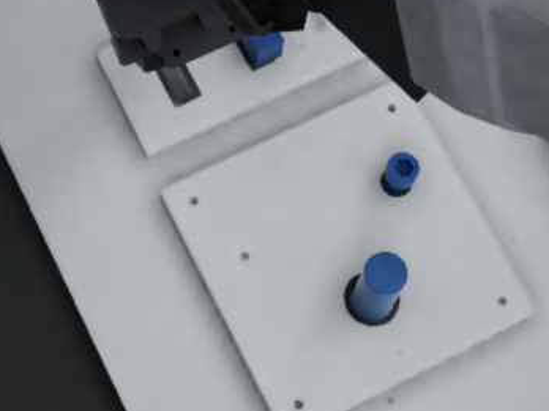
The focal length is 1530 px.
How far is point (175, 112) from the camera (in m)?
0.621
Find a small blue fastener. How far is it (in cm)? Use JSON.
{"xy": [403, 162], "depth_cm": 60.4}
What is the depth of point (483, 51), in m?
0.297
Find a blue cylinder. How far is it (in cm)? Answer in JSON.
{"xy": [373, 293], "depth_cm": 56.1}
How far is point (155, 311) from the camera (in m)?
0.599
